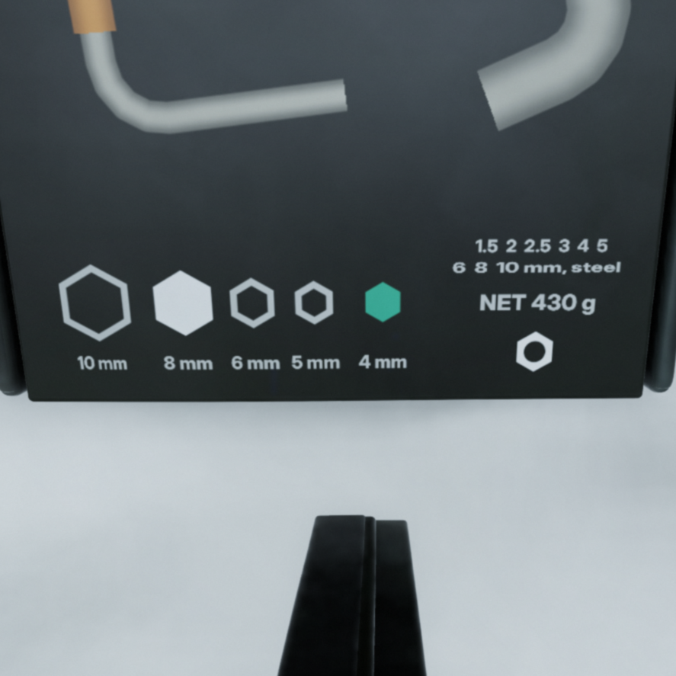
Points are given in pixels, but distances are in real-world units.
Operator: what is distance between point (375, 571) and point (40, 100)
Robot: ~7.0 cm
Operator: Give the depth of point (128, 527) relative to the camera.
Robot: ~13.4 cm
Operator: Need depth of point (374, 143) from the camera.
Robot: ~8.3 cm
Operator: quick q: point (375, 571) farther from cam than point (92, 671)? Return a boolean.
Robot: false
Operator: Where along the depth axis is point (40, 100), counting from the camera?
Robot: ~8.4 cm
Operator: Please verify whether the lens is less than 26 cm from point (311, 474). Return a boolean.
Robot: true
